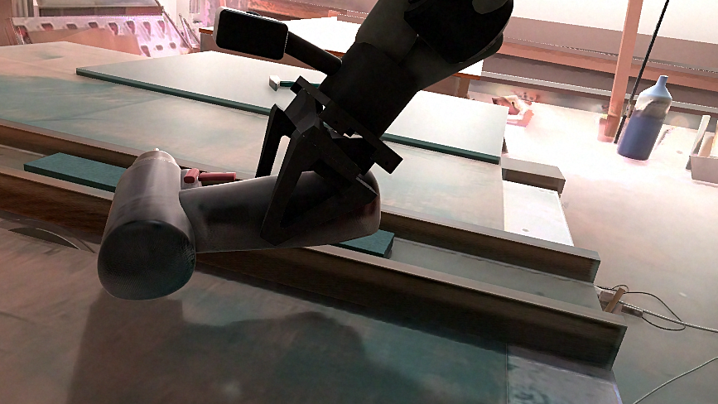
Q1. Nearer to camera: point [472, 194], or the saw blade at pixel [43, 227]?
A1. the saw blade at pixel [43, 227]

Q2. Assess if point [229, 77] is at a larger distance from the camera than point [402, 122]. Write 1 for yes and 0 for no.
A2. 1

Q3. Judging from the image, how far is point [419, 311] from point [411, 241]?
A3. ~120 millimetres

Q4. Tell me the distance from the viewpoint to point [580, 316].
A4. ~414 millimetres

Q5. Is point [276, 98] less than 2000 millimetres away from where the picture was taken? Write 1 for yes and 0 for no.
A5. 1

